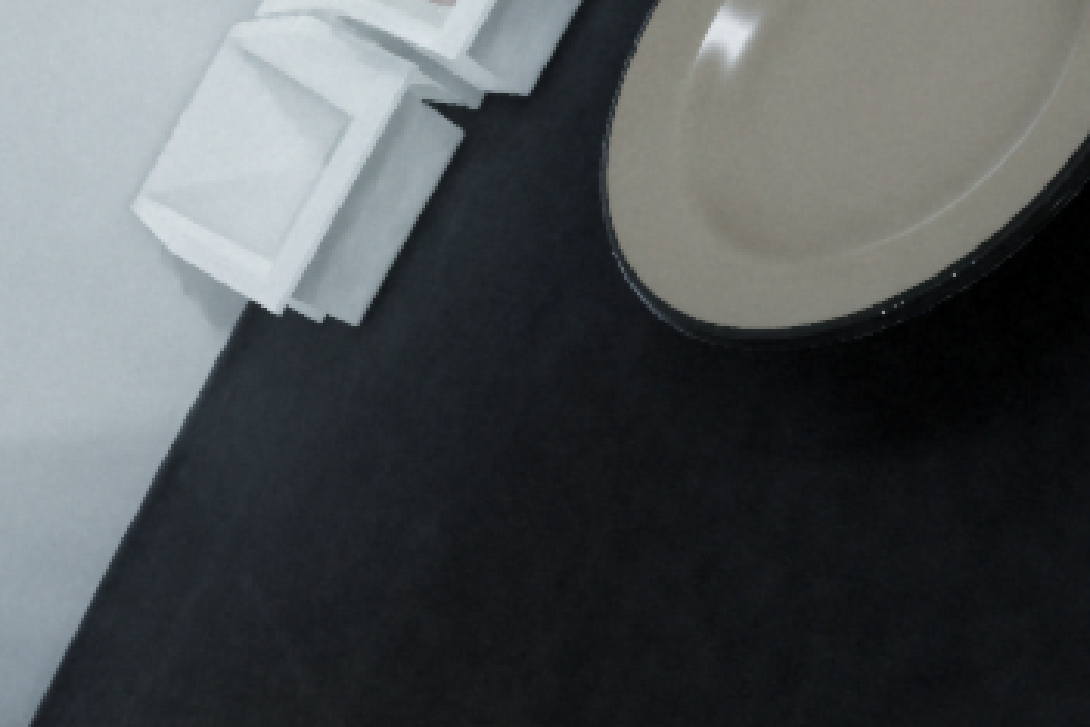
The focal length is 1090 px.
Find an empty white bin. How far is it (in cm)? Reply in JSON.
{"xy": [333, 212], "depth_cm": 59.5}
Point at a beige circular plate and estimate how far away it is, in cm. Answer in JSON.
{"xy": [815, 107], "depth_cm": 35.5}
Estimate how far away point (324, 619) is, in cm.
52.6
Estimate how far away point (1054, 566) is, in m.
0.240
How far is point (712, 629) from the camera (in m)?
0.328
